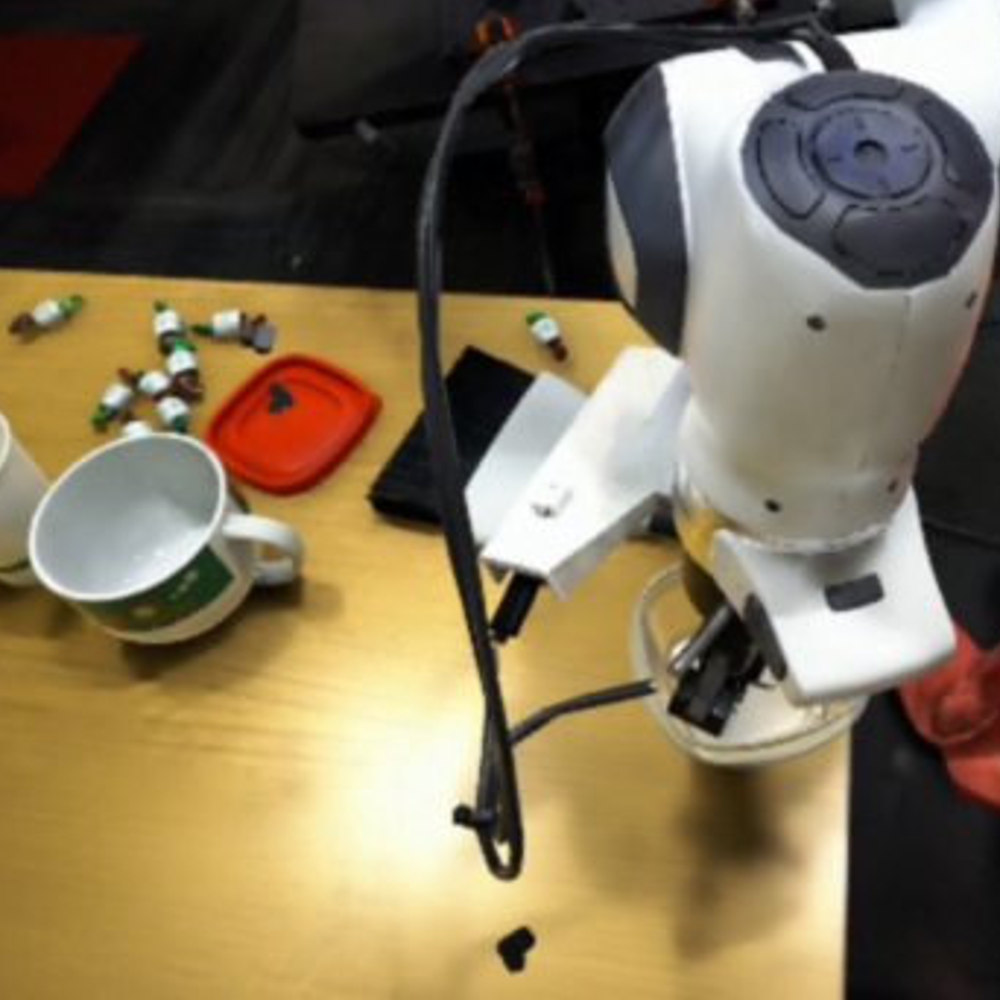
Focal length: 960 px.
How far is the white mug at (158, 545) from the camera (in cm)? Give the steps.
Real size ≈ 13.5 cm
Opposite edges: (74, 465), (228, 613)
Apparent size = sqrt((228 - 74)^2 + (613 - 465)^2) = 214 px
Depth = focal length * real size / apparent size = 960 * 13.5 / 214 = 60.6 cm
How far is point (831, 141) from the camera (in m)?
0.258
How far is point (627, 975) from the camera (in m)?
0.489
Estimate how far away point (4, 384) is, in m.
0.776
